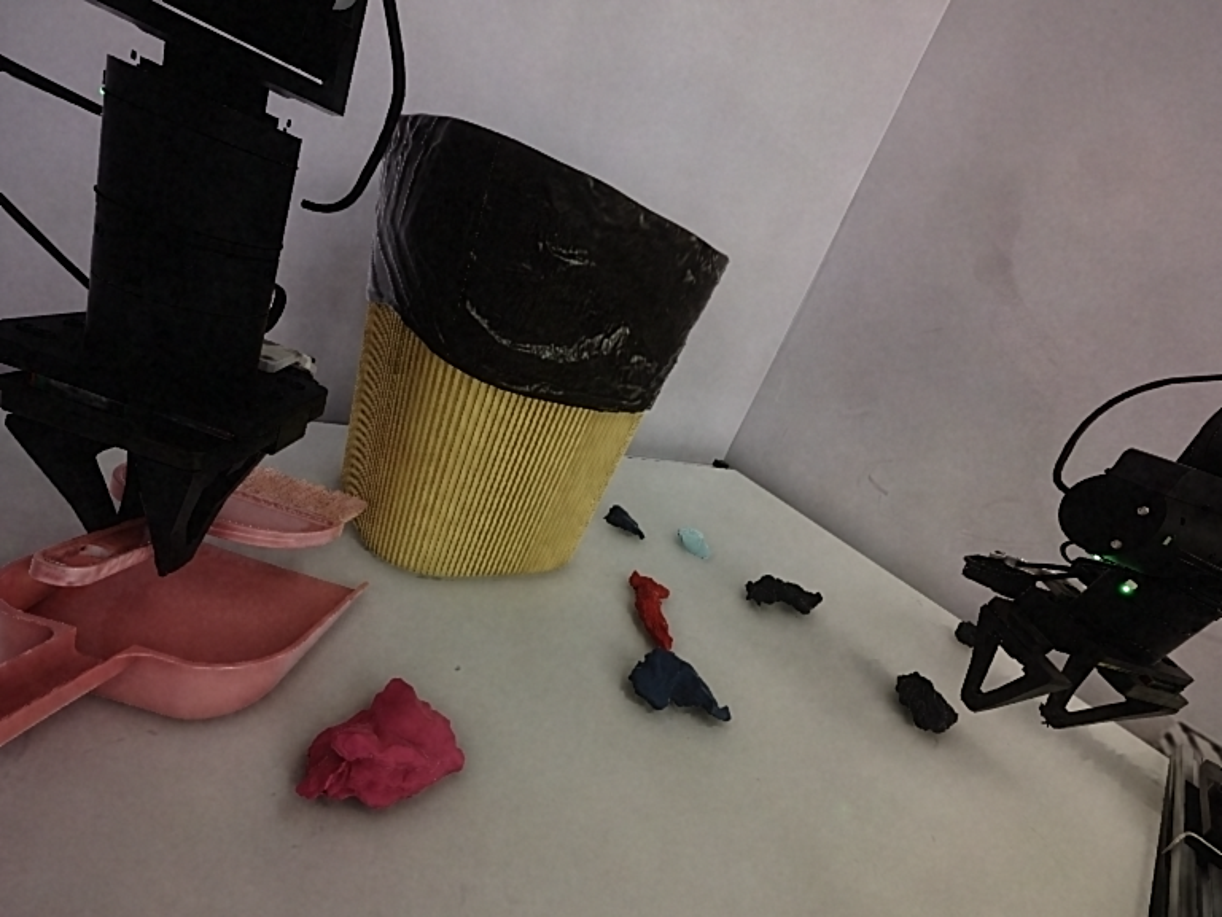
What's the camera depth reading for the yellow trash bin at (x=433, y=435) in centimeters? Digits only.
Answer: 36.2
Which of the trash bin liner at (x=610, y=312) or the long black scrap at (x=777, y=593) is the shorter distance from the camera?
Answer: trash bin liner
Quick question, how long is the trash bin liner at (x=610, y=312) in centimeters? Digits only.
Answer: 24.6
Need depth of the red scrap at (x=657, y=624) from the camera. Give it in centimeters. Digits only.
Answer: 44.4
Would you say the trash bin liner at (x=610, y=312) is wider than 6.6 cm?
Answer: yes
